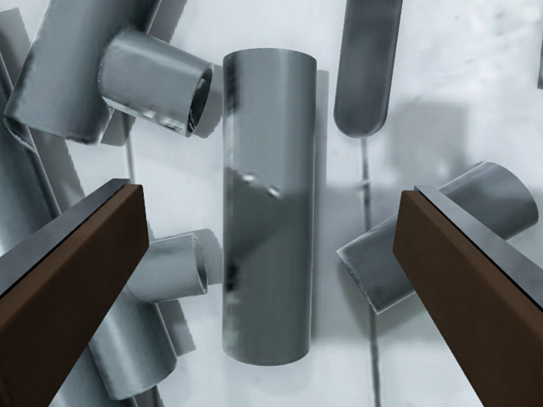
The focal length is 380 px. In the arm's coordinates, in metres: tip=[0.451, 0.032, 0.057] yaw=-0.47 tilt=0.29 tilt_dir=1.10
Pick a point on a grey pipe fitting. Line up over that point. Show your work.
Grey pipe fitting: at (70, 84)
Where the gripper would land: (271, 201)
Error right in the image ~ -0.066 m
Error up in the image ~ 0.036 m
Image right, in the arm's axes = (cos(yaw), sin(yaw)) = (cos(-0.47), sin(-0.47)) = (0.892, -0.453)
Image up, in the arm's axes = (-sin(yaw), cos(yaw)) = (0.453, 0.892)
Move = error right * image right + error up * image up = -0.066 * (0.892, -0.453) + 0.036 * (0.453, 0.892) = (-0.043, 0.062) m
Goal = tip + move = (0.451, 0.032) + (-0.043, 0.062) = (0.408, 0.094) m
Length of the move = sqrt((-0.043)**2 + 0.062**2) = 0.075 m
Lined up already (within 0.02 m)? 0.075 >= 0.02, so no
